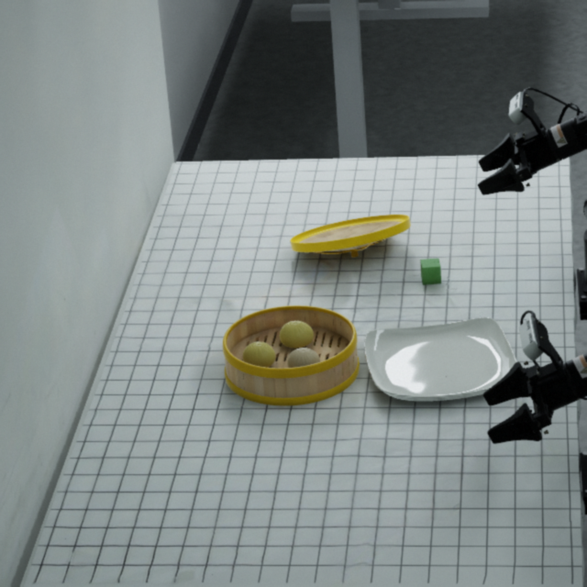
Give the depth of the white square plate seen at (439, 373) relative to the camera. Reply in plain English.
The white square plate seen at (439, 373) appears at a camera distance of 3.45 metres.
Width across the yellow steamed bun seen at (299, 336), please. Reply in plain English.
The yellow steamed bun seen at (299, 336) has a width of 0.06 metres.
Give the depth of the yellow steamed bun seen at (299, 336) relative to the camera. Reply in plain English.
The z-distance from the camera to the yellow steamed bun seen at (299, 336) is 3.50 metres.
